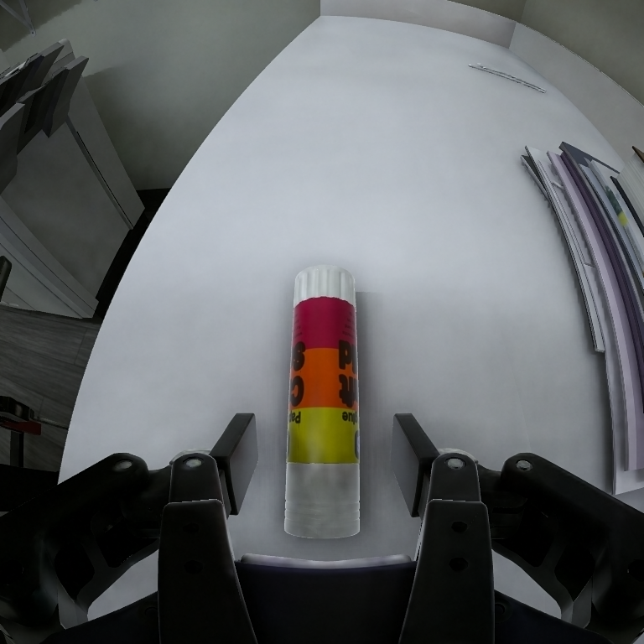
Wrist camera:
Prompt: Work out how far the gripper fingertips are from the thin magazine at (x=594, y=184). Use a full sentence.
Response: The separation between the fingertips and the thin magazine at (x=594, y=184) measures 27.6 cm.

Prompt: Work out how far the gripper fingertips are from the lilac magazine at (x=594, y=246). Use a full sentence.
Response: The separation between the fingertips and the lilac magazine at (x=594, y=246) measures 22.1 cm.

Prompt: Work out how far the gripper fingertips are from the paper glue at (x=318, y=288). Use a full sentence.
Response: The separation between the fingertips and the paper glue at (x=318, y=288) measures 6.2 cm.

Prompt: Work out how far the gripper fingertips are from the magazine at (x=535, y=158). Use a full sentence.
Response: The separation between the fingertips and the magazine at (x=535, y=158) measures 30.9 cm.

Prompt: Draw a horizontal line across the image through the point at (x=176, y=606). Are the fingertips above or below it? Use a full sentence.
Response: The fingertips appear above the point at (x=176, y=606) in the image.

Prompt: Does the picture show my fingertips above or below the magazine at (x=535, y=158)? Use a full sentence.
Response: The fingertips appear below the magazine at (x=535, y=158) in the picture.

